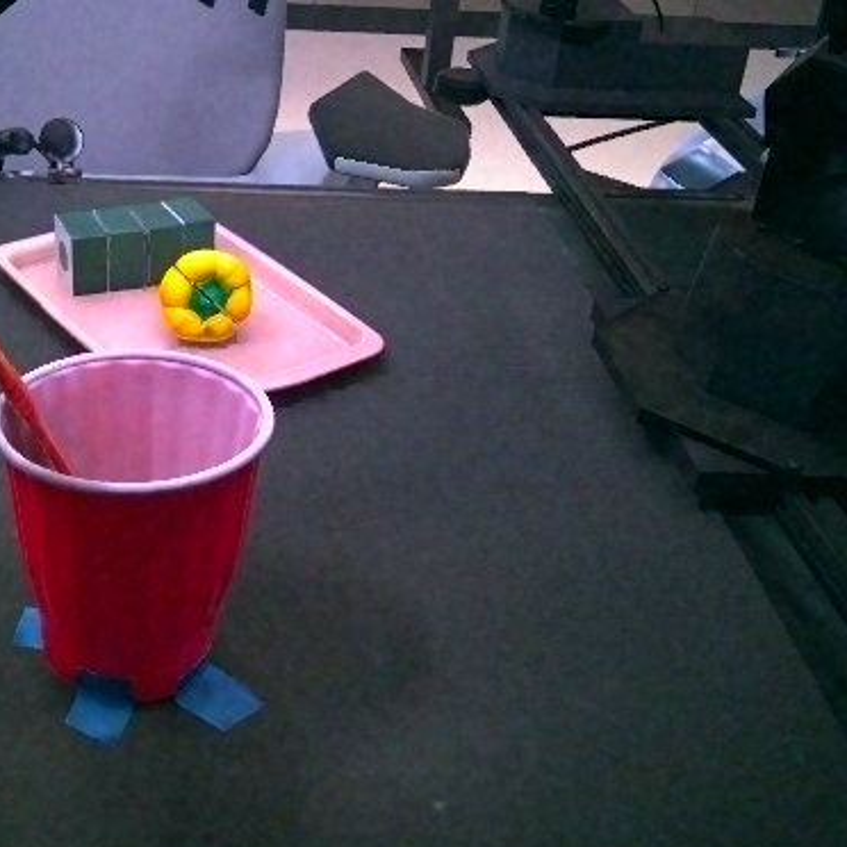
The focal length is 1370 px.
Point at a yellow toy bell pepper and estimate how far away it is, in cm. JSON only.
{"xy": [201, 265], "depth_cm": 74.2}
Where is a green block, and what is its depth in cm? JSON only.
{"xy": [124, 272], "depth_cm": 80.7}
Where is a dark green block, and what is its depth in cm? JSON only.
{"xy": [187, 210], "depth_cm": 82.4}
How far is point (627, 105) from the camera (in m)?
1.107
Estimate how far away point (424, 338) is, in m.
0.794
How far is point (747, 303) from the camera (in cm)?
66.6
